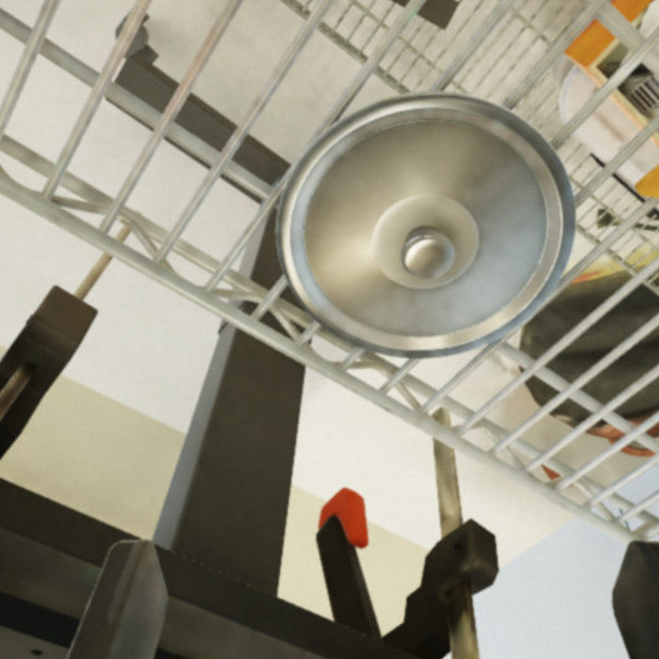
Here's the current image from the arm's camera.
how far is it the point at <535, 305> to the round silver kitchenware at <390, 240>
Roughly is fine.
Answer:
6 cm
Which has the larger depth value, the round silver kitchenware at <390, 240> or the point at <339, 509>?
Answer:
the point at <339, 509>
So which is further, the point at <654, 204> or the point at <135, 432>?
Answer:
the point at <135, 432>
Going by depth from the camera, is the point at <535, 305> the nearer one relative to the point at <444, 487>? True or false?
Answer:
true
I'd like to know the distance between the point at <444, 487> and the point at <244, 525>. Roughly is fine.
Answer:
14 cm
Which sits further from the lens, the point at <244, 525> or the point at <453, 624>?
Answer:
the point at <244, 525>
